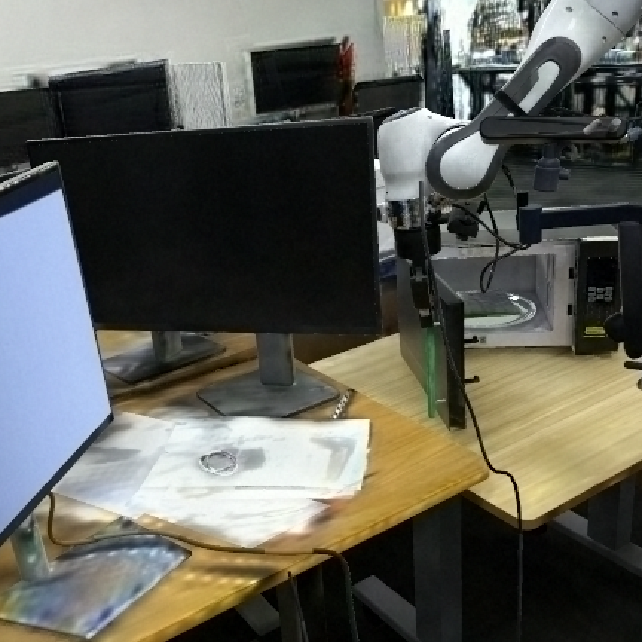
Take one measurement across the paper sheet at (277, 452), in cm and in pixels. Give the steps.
Physical span ≈ 32.9 cm
Edges: (166, 451), (365, 454)
Span in pixels = sqrt((365 - 166)^2 + (454 - 451)^2) = 199 px
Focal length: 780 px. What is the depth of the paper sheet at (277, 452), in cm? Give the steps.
Distance from the camera = focal length * physical span / span in pixels = 780 * 32.9 / 199 = 129.0 cm
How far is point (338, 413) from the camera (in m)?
1.358
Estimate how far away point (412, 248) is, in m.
1.267
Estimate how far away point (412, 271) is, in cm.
127.9
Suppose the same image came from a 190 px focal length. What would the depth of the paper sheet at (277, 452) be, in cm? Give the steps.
Distance from the camera = focal length * physical span / span in pixels = 190 * 32.9 / 199 = 31.4 cm
